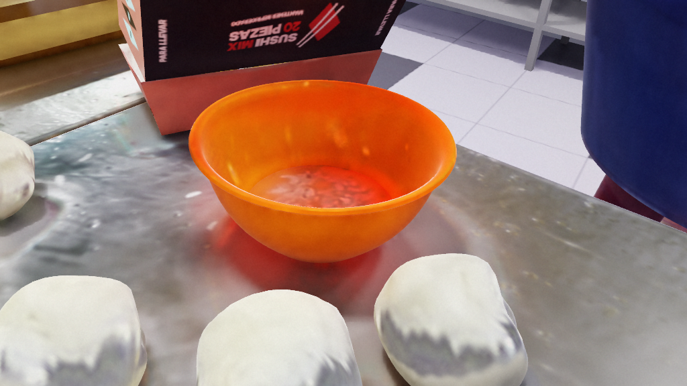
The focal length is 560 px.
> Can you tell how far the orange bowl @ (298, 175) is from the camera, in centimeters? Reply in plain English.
Somewhere near 40.9 centimeters.
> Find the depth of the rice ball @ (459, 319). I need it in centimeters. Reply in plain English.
Estimated at 25.4 centimeters.
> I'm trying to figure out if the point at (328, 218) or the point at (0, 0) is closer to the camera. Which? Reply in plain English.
The point at (328, 218), I think.
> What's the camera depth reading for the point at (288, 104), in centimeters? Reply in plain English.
Maybe 41.1 centimeters.
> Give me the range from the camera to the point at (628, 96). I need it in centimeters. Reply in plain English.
It's 56.0 centimeters away.
